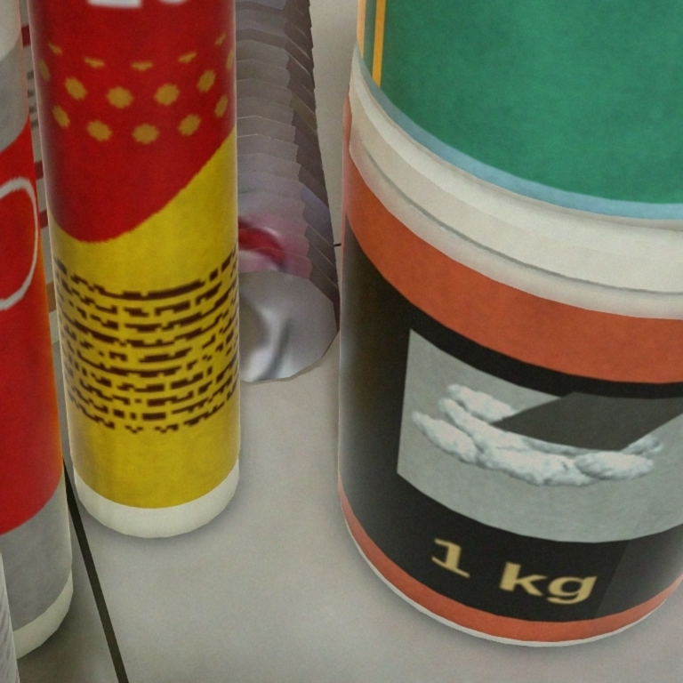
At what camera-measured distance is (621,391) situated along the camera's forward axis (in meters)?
0.26

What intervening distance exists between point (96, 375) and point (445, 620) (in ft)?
0.35

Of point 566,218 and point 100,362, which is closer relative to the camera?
point 566,218

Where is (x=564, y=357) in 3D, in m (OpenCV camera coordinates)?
(0.042, 0.003, 0.252)

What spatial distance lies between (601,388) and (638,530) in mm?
53

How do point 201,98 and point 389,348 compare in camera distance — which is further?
point 389,348

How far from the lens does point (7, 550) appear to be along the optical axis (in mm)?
289

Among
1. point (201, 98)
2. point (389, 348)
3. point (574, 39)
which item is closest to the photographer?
point (574, 39)

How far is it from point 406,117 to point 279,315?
0.424 feet

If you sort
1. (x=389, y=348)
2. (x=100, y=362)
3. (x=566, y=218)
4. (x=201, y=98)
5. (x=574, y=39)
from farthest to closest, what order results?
(x=100, y=362), (x=389, y=348), (x=201, y=98), (x=566, y=218), (x=574, y=39)

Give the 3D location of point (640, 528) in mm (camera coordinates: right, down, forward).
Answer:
(67, 42, 294)

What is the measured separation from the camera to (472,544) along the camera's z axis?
0.997ft

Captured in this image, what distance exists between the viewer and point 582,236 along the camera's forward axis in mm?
234

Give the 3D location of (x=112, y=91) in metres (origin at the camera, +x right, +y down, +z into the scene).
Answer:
(-0.043, -0.048, 0.252)

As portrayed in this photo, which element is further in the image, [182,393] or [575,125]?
[182,393]

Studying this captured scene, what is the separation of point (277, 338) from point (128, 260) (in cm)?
9.8

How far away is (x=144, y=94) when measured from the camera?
0.829 ft

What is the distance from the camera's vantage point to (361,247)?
0.28m

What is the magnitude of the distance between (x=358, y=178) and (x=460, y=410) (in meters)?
0.05

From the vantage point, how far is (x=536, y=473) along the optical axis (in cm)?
27.9

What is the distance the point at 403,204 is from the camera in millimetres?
256

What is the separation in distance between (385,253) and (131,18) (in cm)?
6.7

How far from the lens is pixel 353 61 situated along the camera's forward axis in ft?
0.89
